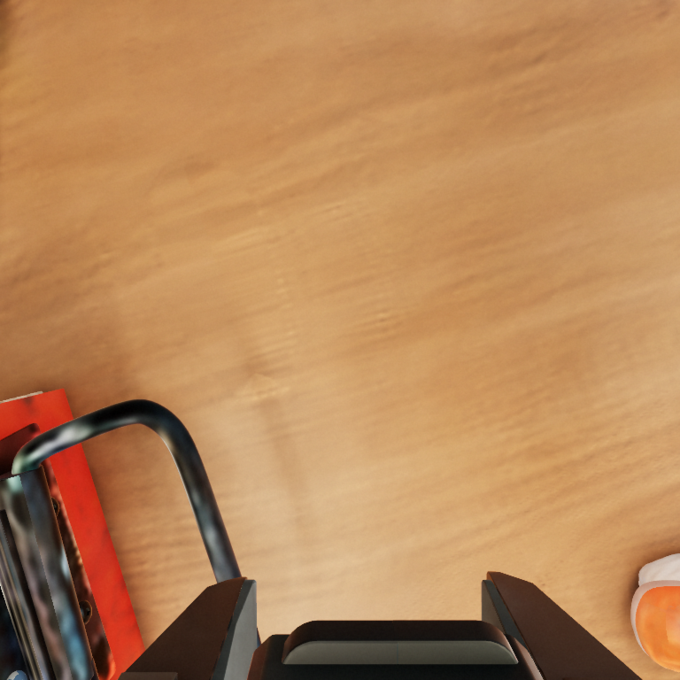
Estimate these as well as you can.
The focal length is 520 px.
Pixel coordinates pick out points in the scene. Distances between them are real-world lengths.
how far pixel 195,455 from pixel 327,591
About 83 millimetres.
Guess how far pixel 202,529 is from the lens.
About 149 millimetres.
Camera distance of pixel 320,336?
About 184 millimetres.
quick check: pixel 407,379 or pixel 195,455 closer to cam?
Pixel 195,455.
How far off is pixel 537,197 from whoever took this picture?
About 172 millimetres.
What is the direct line distance between pixel 537,197 and pixel 297,526?
About 143 millimetres.
how far is it pixel 407,379 to pixel 202,529
About 82 millimetres.
